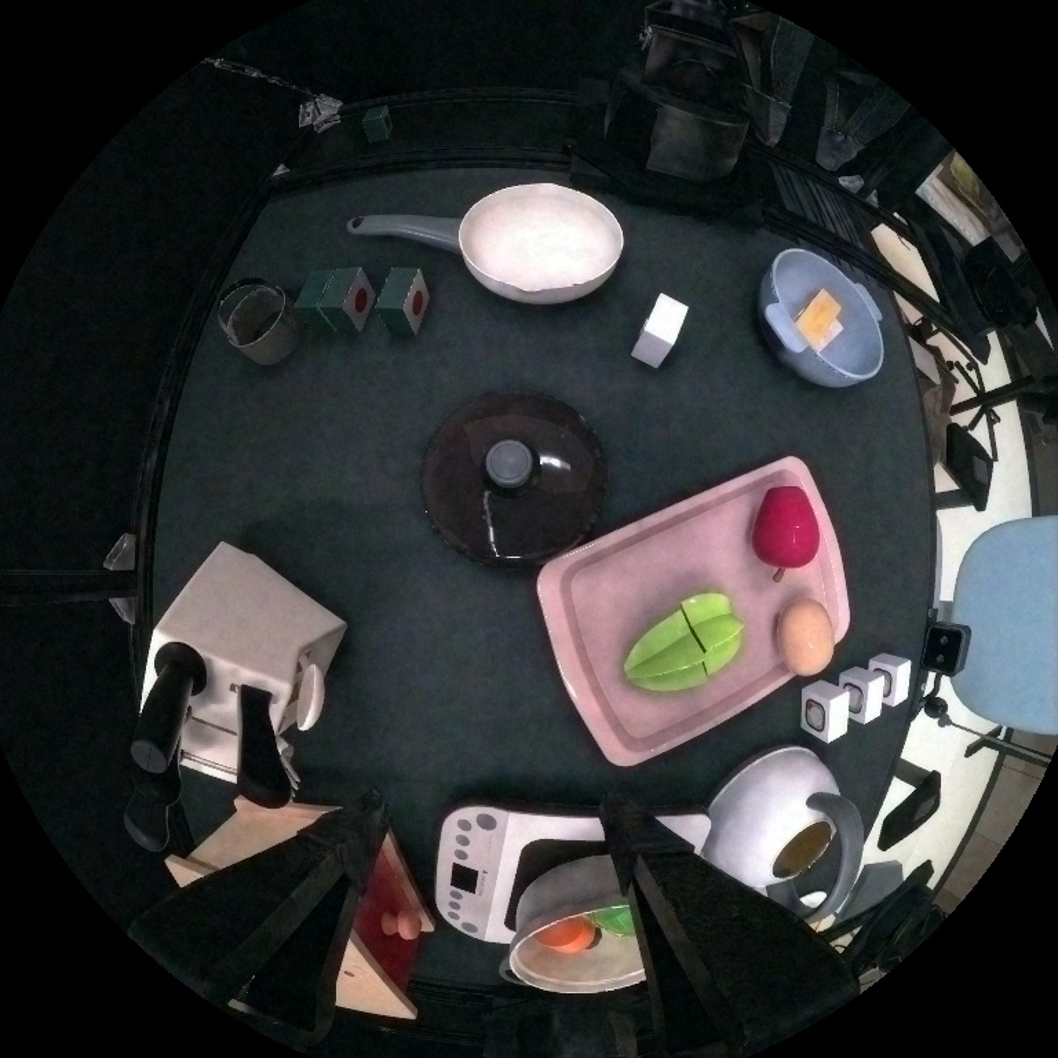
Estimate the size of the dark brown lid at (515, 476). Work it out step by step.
Actual size ≈ 11.2 cm
Endpoints: (447, 545), (579, 413)
Size in pixels = √((579 − 447)² + (545 − 413)²) = 187 px
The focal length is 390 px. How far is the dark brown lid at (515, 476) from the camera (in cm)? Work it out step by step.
Depth = focal length × actual size / size in pixels = 390 × 11.2 / 187 = 23.4 cm
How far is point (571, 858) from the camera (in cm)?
19.2
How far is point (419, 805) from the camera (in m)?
0.22
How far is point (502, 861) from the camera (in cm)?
19.1
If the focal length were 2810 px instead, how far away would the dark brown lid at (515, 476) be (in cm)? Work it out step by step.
Depth = focal length × actual size / size in pixels = 2810 × 11.2 / 187 = 168.3 cm
